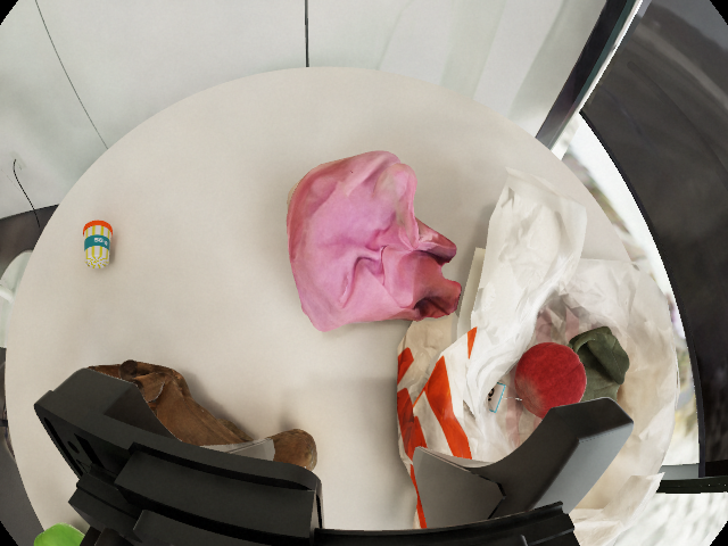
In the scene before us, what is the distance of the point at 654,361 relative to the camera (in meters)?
0.257

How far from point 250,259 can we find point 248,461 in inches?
11.88

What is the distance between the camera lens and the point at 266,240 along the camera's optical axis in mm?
326

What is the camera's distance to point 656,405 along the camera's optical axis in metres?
0.224

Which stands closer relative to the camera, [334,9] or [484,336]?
[484,336]

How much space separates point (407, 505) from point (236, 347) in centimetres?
22.2

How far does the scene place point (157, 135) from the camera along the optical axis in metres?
0.399

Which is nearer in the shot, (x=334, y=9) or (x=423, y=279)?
(x=423, y=279)

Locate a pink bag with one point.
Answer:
(346,266)

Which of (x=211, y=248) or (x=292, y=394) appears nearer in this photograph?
(x=292, y=394)

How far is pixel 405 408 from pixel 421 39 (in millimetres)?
1046

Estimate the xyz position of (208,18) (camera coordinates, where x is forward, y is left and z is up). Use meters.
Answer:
(0.629, 0.490, 0.802)

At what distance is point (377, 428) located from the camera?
9.87 inches

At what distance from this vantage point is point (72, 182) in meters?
1.090

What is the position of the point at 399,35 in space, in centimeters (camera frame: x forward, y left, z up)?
(77.0, -11.6, 76.8)

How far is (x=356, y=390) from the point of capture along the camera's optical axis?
26.5cm

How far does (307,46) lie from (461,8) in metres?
0.513

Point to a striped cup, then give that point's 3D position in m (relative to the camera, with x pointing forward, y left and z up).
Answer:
(98, 259), at (0.272, 0.326, 0.016)

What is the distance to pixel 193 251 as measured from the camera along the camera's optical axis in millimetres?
311
